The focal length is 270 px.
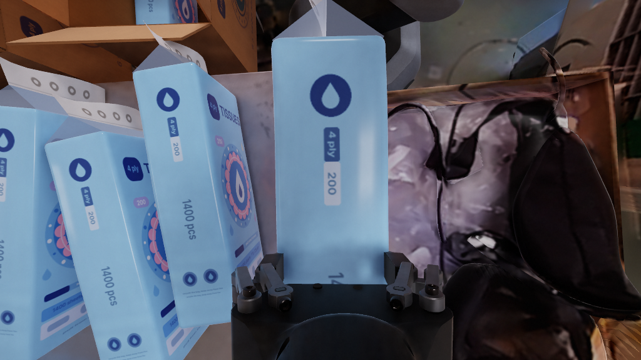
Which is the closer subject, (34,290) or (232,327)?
(232,327)

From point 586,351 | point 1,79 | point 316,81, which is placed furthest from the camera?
point 1,79

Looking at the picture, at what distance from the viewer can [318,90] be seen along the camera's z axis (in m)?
0.193

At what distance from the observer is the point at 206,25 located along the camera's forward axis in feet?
1.548

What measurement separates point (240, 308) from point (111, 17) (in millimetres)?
751

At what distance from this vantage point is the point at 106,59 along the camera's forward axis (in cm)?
73.0

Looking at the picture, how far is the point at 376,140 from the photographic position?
0.194 meters

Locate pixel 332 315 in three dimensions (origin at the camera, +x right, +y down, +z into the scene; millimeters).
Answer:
(4, 44, 88)

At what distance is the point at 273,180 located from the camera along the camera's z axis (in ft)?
1.655

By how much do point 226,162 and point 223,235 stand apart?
0.348 ft

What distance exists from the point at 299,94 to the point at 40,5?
54.8cm

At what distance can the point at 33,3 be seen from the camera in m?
0.428

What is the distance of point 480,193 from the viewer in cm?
45.6

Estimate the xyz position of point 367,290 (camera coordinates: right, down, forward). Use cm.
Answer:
(2.3, 5.4, 13.1)

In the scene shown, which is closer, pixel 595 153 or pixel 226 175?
pixel 226 175

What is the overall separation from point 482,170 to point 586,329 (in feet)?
0.786

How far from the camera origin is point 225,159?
38.4 cm

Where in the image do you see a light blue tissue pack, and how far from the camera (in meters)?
(340, 101), 0.193 meters
